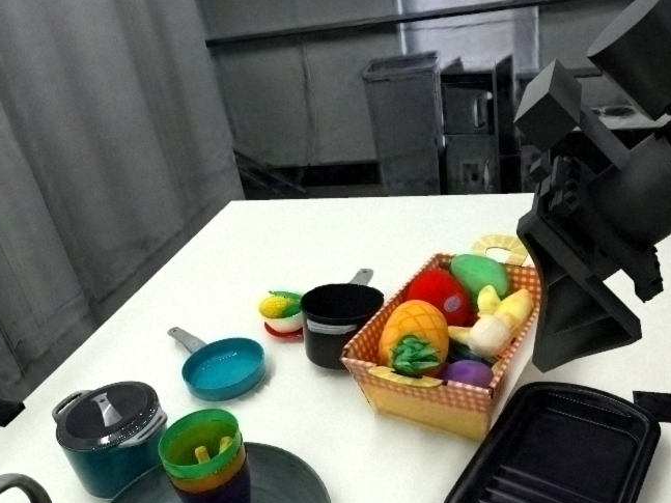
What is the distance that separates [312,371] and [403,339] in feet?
0.72

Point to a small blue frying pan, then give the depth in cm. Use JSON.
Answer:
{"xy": [213, 379], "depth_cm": 86.4}

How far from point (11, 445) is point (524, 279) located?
2.313 ft

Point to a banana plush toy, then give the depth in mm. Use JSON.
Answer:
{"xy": [503, 327], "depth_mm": 722}

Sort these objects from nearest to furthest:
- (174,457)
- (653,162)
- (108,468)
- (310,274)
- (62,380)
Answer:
(653,162) → (174,457) → (108,468) → (62,380) → (310,274)

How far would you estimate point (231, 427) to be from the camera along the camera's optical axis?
621 mm

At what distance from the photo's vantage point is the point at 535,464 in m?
0.65

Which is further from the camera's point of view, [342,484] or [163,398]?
[163,398]

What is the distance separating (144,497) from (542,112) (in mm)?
569

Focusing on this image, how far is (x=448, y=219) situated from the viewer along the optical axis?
121.8 cm

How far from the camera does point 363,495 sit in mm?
648

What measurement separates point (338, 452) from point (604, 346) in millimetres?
398

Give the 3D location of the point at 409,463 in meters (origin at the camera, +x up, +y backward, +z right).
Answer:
(-0.233, -0.677, 0.081)

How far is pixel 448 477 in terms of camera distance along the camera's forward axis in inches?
25.63

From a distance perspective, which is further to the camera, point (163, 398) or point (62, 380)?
point (62, 380)

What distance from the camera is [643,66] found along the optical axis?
0.33m

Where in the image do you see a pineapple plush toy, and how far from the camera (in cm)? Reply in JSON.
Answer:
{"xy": [419, 320], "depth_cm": 69.9}

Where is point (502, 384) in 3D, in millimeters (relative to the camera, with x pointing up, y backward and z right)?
(-140, -645, 175)

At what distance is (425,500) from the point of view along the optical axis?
629 millimetres

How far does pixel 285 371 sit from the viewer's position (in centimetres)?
85.8
